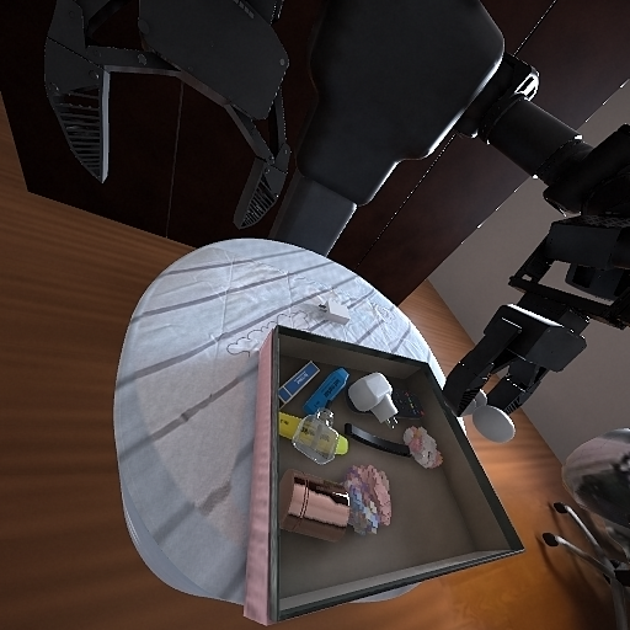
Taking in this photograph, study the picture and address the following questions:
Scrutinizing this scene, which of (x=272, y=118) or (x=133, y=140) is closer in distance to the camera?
(x=272, y=118)

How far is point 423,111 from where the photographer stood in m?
0.482

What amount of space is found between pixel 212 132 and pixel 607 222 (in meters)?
1.354

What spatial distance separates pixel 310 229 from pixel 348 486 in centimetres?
61.1

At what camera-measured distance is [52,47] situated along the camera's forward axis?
0.122 metres

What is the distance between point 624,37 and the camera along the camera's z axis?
1014 millimetres

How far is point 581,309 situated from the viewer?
230 millimetres

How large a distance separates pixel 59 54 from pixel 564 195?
0.672 meters

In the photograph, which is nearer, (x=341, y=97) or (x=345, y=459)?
(x=345, y=459)

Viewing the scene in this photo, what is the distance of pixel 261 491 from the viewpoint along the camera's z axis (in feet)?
0.658

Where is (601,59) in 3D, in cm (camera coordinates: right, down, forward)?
(128.1, -114.3, 105.7)

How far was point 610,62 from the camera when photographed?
106.7cm

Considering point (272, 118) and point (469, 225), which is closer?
point (272, 118)

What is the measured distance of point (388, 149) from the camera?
0.544m

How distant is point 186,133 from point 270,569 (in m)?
1.455

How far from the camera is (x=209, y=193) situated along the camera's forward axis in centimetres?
125.8

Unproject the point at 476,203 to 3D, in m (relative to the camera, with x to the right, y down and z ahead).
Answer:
(1.015, -0.699, 1.480)
